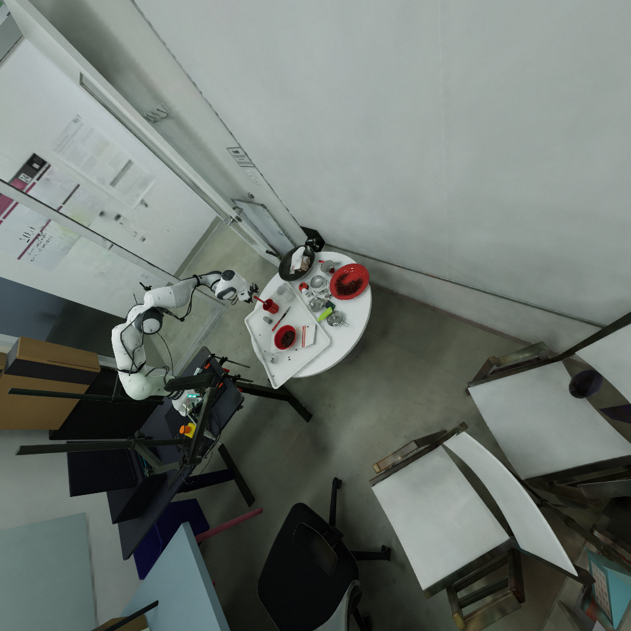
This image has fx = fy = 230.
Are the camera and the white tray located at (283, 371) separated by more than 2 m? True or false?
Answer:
False.
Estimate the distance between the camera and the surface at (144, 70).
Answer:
About 1.33 m from the camera.
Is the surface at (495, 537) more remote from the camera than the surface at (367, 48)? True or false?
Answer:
True.
